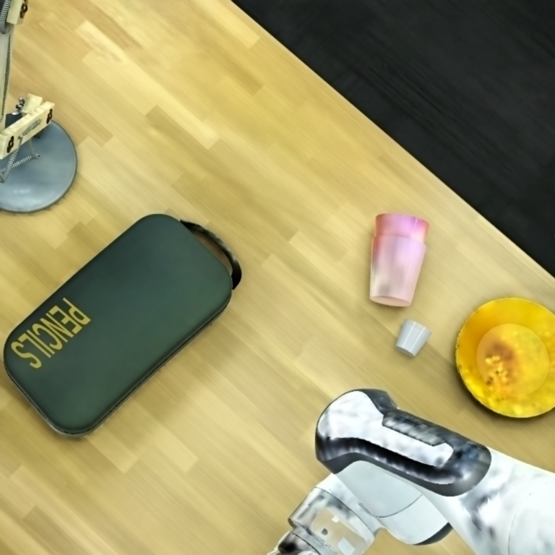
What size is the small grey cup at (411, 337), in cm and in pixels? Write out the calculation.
Physical size ≈ 4.7 cm
Opposite edges: (404, 353), (419, 323)
Size in pixels = √((419 − 404)² + (353 − 323)²) = 34 px
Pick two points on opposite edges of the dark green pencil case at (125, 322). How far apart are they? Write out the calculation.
Physical size ≈ 16.6 cm
Opposite edges: (78, 270), (164, 364)
Size in pixels = √((164 − 78)² + (364 − 270)²) = 127 px
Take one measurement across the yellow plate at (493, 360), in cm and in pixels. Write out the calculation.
Physical size ≈ 16.6 cm
Opposite edges: (505, 297), (505, 415)
Size in pixels = 415 − 297 = 118 px
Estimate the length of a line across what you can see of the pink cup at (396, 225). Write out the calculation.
Physical size ≈ 7.3 cm
Opposite edges: (375, 223), (427, 230)
Size in pixels = √((427 − 375)² + (230 − 223)²) = 52 px
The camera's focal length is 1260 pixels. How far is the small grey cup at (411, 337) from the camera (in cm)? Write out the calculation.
Distance = focal length × physical size ÷ size in pixels = 1260 × 4.7 ÷ 34 = 174.2 cm
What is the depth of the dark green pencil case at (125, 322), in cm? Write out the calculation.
Distance = focal length × physical size ÷ size in pixels = 1260 × 16.6 ÷ 127 = 164.7 cm
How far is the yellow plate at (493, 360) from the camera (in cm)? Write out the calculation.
Distance = focal length × physical size ÷ size in pixels = 1260 × 16.6 ÷ 118 = 177.3 cm
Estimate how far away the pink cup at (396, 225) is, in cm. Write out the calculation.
Distance = focal length × physical size ÷ size in pixels = 1260 × 7.3 ÷ 52 = 176.9 cm
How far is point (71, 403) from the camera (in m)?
1.598
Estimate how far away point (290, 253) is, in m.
1.773
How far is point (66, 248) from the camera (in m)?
1.736
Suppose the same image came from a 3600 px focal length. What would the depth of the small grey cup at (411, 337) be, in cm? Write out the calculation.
Distance = focal length × physical size ÷ size in pixels = 3600 × 4.7 ÷ 34 = 497.6 cm
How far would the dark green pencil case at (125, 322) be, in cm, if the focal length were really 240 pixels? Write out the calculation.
Distance = focal length × physical size ÷ size in pixels = 240 × 16.6 ÷ 127 = 31.4 cm
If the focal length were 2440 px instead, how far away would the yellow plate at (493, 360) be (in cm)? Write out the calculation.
Distance = focal length × physical size ÷ size in pixels = 2440 × 16.6 ÷ 118 = 343.3 cm
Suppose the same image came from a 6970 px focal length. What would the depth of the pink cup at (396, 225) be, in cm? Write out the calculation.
Distance = focal length × physical size ÷ size in pixels = 6970 × 7.3 ÷ 52 = 978.5 cm
